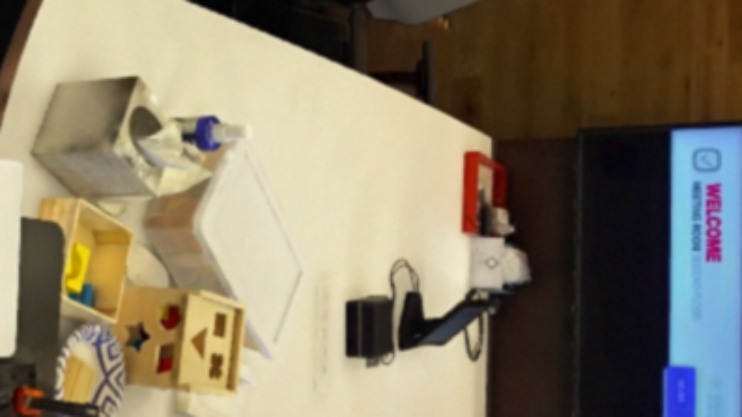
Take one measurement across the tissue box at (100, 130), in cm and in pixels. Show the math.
Physical span ≈ 15.8 cm
Edges: (100, 78), (100, 197)
Apparent span = 197 − 78 = 119 px
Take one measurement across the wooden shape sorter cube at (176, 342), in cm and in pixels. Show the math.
Physical span ≈ 14.1 cm
Edges: (172, 390), (182, 288)
Apparent span = √((182 − 172)² + (390 − 288)²) = 102 px
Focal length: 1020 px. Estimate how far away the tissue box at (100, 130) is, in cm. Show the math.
Distance from the camera = focal length × physical span / apparent span = 1020 × 15.8 / 119 = 135.4 cm
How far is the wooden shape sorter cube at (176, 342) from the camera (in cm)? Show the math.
Distance from the camera = focal length × physical span / apparent span = 1020 × 14.1 / 102 = 141.0 cm
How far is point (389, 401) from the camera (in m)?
2.48
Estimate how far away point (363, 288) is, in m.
2.33
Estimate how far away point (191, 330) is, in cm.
141.2
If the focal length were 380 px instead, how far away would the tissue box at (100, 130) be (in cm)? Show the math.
Distance from the camera = focal length × physical span / apparent span = 380 × 15.8 / 119 = 50.5 cm
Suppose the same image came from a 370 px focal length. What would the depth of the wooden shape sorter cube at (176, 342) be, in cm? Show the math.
Distance from the camera = focal length × physical span / apparent span = 370 × 14.1 / 102 = 51.1 cm
